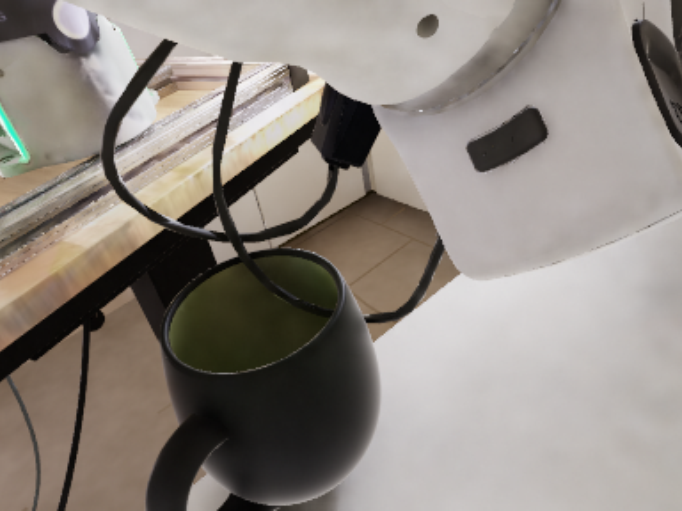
Please tell me the depth of the spot at pixel [329, 251] as seen from the camera. Roughly is fine.
About 1.78m.
Check which of the spot at pixel [377, 16] and the spot at pixel [343, 313] is farther from the camera.
The spot at pixel [343, 313].
Length of the straight line joining the spot at pixel [663, 256] and the spot at pixel [377, 16]? Roughly is fine.
About 0.36m.
